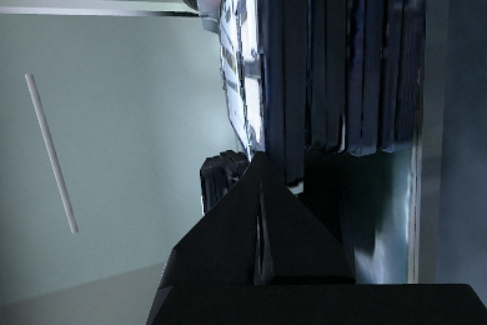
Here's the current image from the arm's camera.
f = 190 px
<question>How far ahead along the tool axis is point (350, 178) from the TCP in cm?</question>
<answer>5.7 cm</answer>
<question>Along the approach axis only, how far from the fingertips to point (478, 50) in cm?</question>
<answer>12.9 cm</answer>
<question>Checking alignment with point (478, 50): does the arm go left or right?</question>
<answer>Right</answer>
